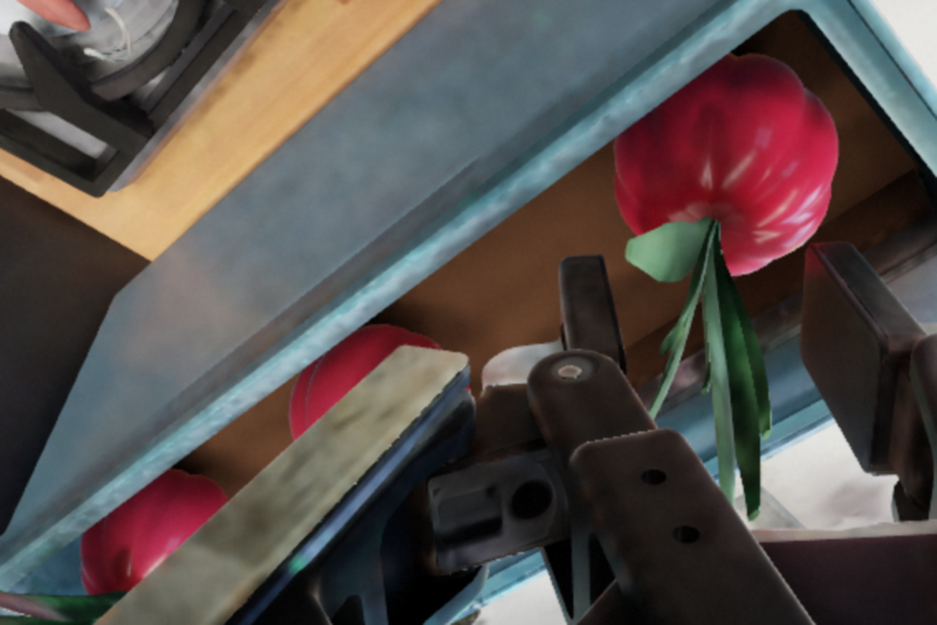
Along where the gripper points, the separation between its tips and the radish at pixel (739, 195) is 8 mm.
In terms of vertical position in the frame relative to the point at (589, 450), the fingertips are further up.
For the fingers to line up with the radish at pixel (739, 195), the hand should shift 6 mm right.
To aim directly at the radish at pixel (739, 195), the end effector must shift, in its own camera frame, up.
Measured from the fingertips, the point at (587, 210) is 58 mm away.
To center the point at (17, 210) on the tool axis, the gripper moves 207 mm left and 53 mm down.
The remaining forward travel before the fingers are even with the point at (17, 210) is 188 mm.
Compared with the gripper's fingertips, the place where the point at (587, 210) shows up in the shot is higher.
